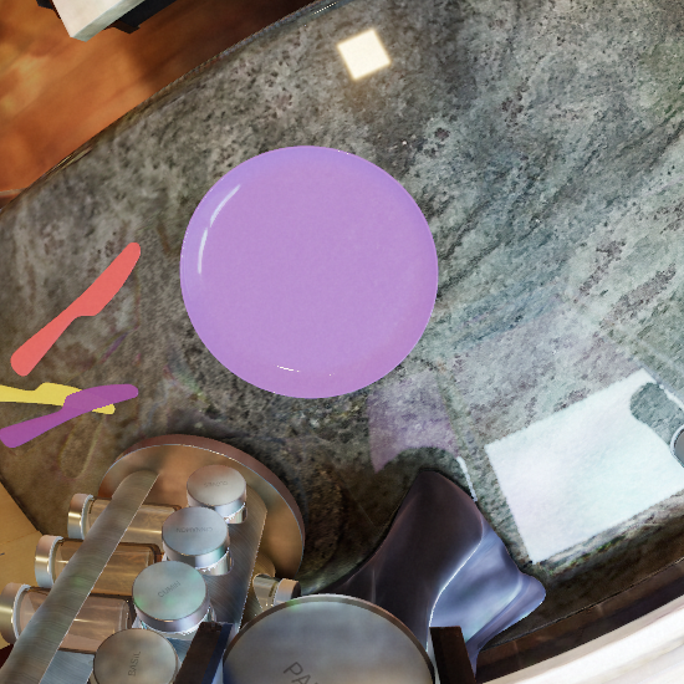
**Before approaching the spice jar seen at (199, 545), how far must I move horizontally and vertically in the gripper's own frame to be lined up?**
left: 3.7 in, down: 3.4 in

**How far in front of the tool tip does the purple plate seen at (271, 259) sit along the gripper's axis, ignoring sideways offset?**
11.9 in

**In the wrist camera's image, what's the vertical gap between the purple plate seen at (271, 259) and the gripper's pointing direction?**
up: 3.6 in

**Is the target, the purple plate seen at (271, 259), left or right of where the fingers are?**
left

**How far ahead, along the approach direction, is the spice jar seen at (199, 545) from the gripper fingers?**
7.8 in

